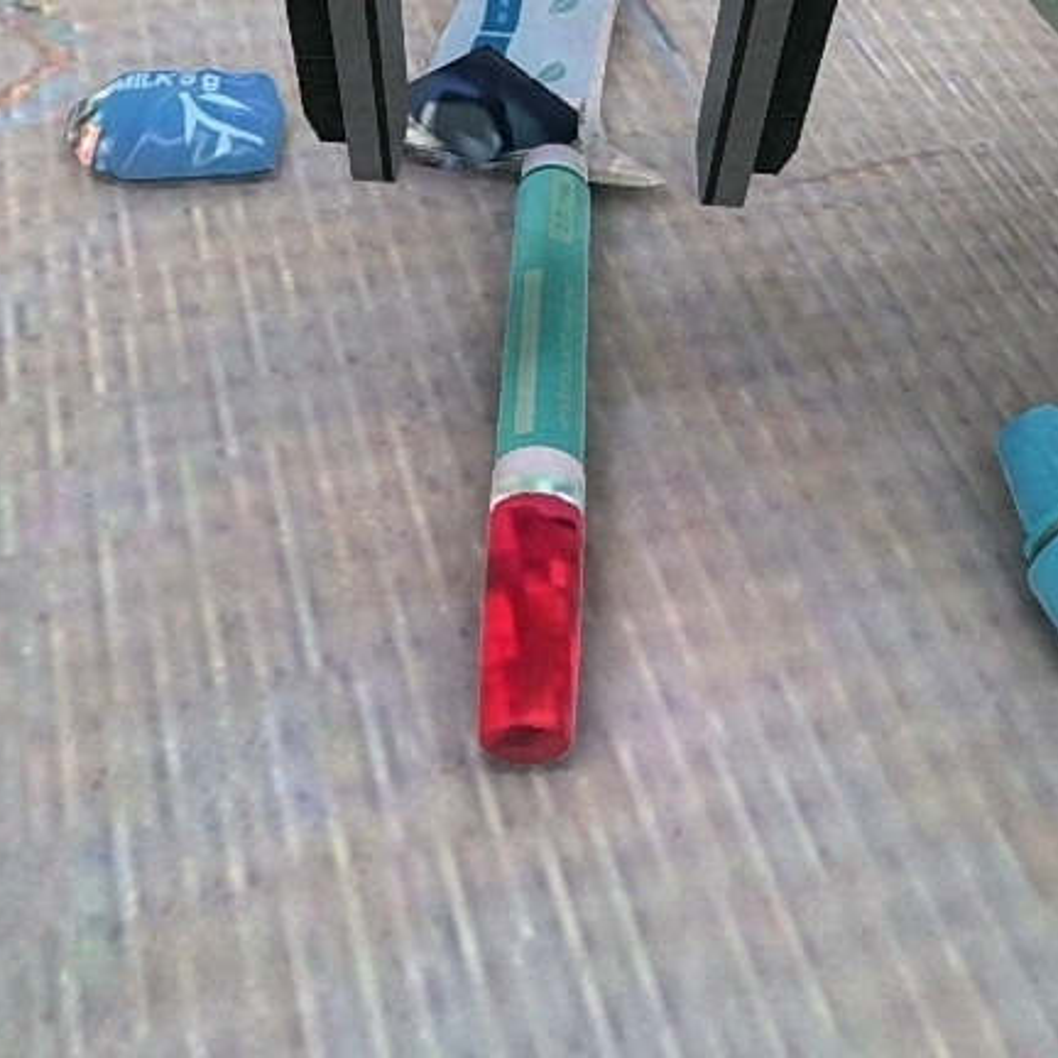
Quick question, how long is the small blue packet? 51 mm
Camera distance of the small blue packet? 271 mm
